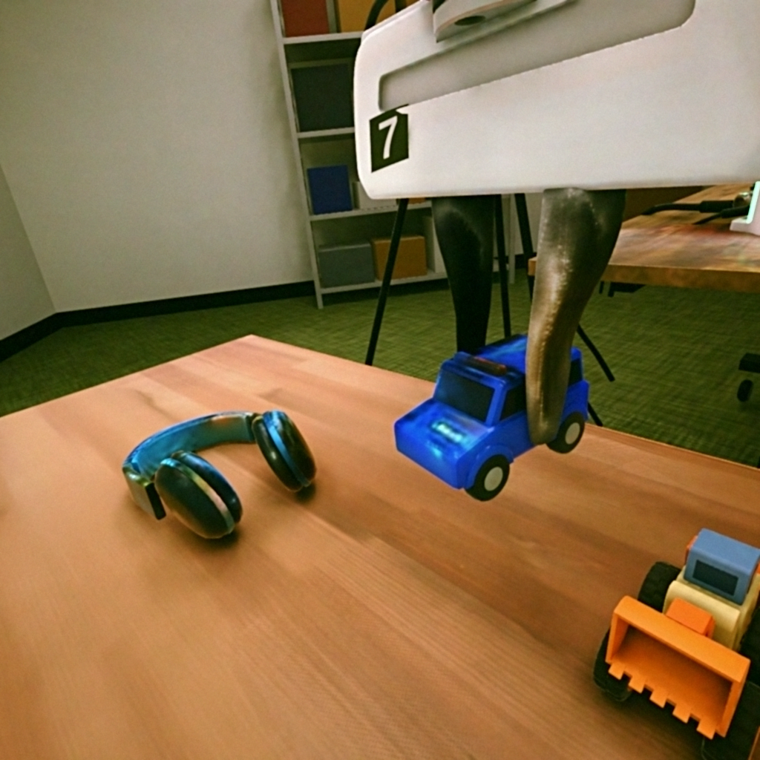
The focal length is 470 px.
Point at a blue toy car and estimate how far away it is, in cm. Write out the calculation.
Location: (467, 387)
Opposite edges: (438, 374), (531, 448)
Apparent size = sqrt((531 - 438)**2 + (448 - 374)**2) = 119 px
Real size ~ 5.5 cm
Depth = focal length * real size / apparent size = 470 * 5.5 / 119 = 21.7 cm
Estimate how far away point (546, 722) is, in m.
0.203
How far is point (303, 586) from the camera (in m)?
0.286
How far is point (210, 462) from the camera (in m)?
0.433
